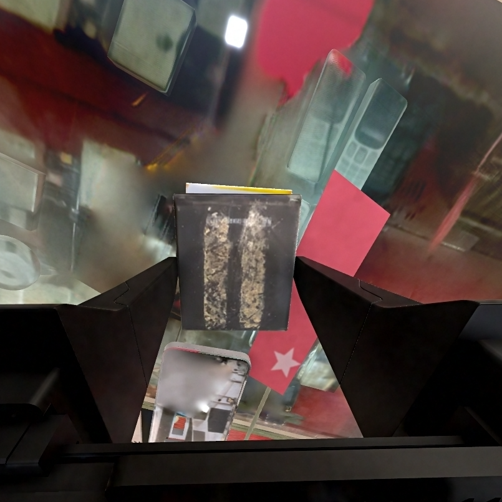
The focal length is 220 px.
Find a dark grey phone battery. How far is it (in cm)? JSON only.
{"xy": [226, 263], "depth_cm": 11.1}
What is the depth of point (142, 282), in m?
0.08
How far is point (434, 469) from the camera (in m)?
0.03
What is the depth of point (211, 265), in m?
0.11
